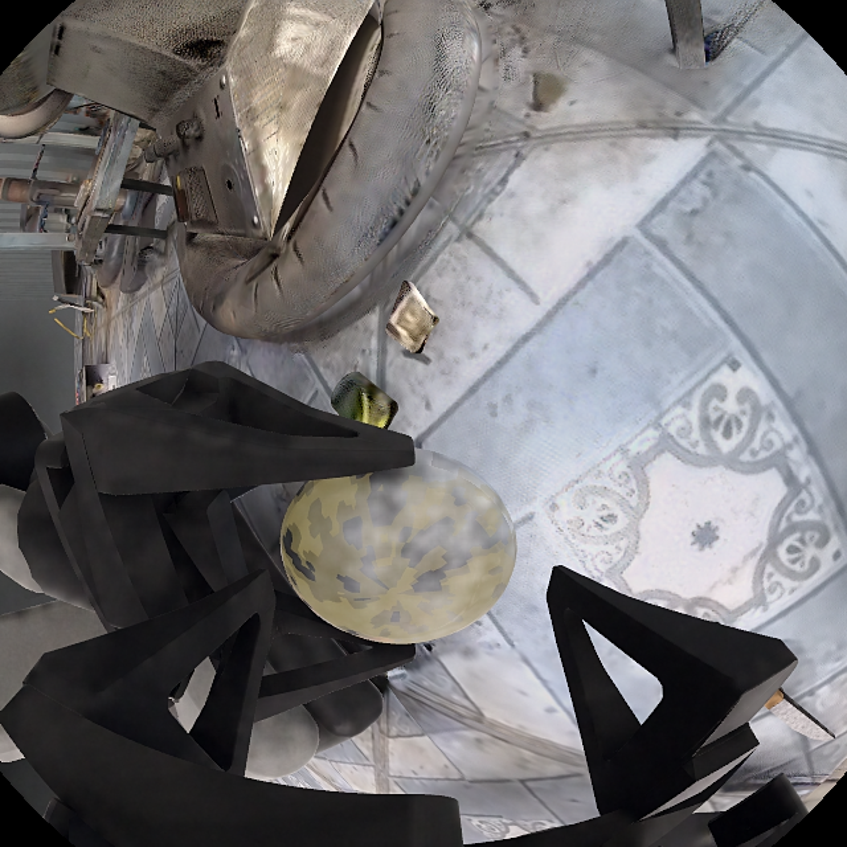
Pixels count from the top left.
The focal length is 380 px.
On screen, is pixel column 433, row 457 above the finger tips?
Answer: Yep.
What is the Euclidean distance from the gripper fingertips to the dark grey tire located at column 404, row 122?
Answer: The dark grey tire is 9.7 in away.
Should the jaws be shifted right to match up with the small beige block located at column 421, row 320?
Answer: Yep.
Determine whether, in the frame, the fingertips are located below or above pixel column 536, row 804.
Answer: The fingertips appear above pixel column 536, row 804 in the frame.
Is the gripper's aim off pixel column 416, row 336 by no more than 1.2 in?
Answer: Nope.
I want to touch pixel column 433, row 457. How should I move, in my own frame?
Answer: Shift 0.3 in right, 1.6 in up and 0.3 in forward.
